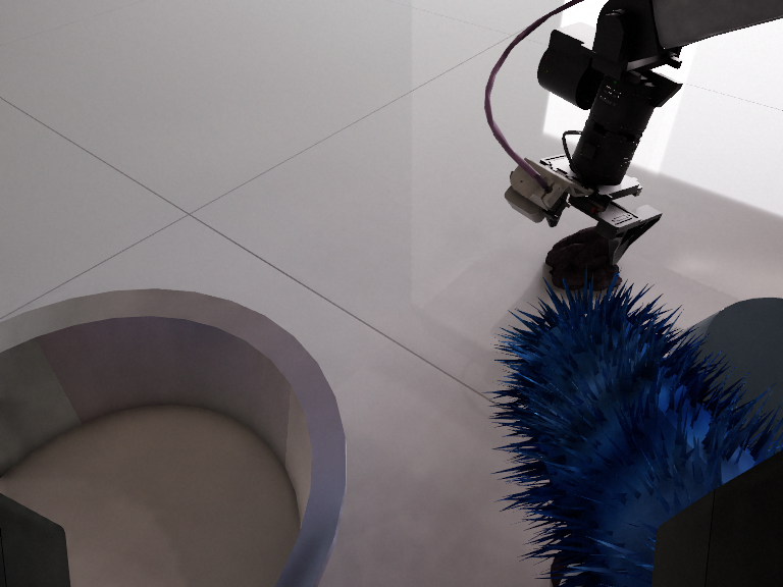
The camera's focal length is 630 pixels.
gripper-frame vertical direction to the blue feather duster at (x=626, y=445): down
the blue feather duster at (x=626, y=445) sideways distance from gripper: right 0.068 m
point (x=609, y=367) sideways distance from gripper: right 0.070 m
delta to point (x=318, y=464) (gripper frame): left 0.046 m, then down 0.139 m, then forward 0.334 m
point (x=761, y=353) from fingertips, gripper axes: right 0.160 m, then down 0.019 m, then forward 0.173 m
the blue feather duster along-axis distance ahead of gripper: 0.075 m
